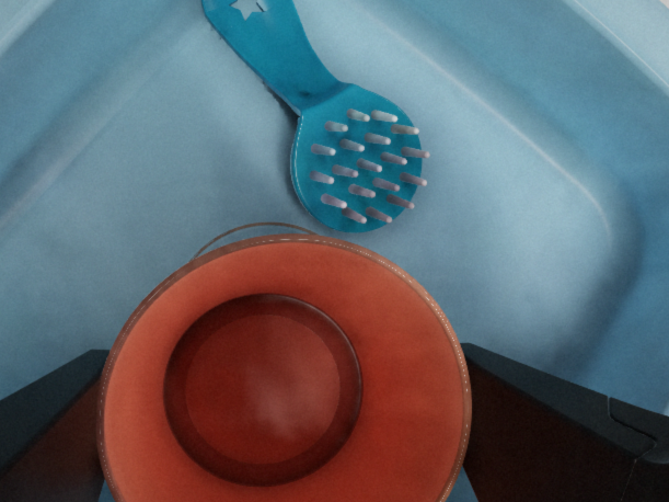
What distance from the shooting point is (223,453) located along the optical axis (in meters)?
0.127

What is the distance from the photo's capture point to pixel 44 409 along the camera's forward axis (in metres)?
0.072

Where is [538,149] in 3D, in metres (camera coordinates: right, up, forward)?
(0.067, 0.031, 0.195)

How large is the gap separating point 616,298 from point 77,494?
167 mm

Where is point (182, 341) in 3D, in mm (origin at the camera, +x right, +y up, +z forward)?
(-31, -19, 126)

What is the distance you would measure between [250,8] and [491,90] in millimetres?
82

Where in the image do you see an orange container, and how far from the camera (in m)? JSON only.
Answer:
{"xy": [244, 423], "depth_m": 0.128}

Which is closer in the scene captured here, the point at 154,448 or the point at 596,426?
the point at 596,426

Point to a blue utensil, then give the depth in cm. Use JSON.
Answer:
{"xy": [352, 172], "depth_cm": 15.7}

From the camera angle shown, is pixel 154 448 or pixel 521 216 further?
pixel 521 216

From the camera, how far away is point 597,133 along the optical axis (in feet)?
0.581

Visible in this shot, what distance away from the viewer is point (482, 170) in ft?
0.631

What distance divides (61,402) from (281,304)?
6.2cm

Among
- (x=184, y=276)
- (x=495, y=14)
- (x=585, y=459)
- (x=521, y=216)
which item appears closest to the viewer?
(x=585, y=459)

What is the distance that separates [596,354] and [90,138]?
165 mm

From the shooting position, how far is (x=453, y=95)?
193mm

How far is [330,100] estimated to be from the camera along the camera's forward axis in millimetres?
165

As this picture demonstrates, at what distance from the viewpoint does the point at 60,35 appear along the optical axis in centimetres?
13.2

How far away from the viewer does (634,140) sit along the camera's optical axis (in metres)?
0.167
